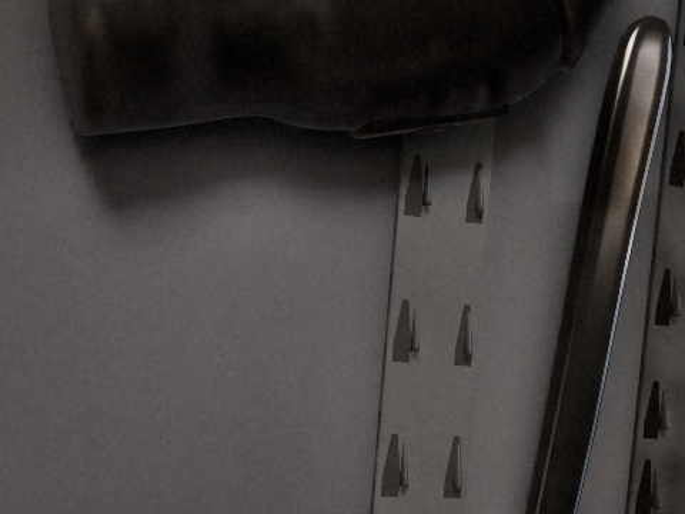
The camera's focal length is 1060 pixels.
The spot at (561,267) and the metal table knife at (602,206) sit about 1.5 centimetres from each other.
The range from the camera to the white perforated strip at (448,334) is 20.2 centimetres.
As far as I can tell, the grey perforated metal strip at (674,407) is 21.6 centimetres from the camera.
The camera is separated from the spot at (2,59) by 18.2 centimetres.
The range from the camera to the spot at (518,254) is 20.9 centimetres.
Between the spot at (120,32) and the spot at (134,142), the one that comes first in depth is the spot at (120,32).
